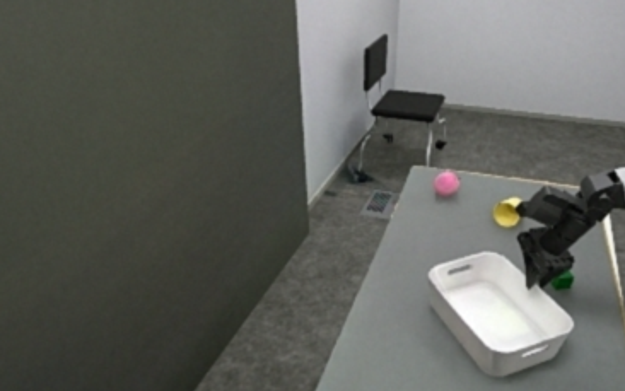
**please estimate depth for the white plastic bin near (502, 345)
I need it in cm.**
97.5 cm

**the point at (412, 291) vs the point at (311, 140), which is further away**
The point at (311, 140)

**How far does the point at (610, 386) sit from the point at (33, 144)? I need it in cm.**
130.9 cm

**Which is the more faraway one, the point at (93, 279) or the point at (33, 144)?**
The point at (93, 279)

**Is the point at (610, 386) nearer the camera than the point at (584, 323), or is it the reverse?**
The point at (610, 386)

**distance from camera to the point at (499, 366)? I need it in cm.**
88.3 cm

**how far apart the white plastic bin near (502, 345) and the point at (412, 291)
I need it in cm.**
25.0 cm

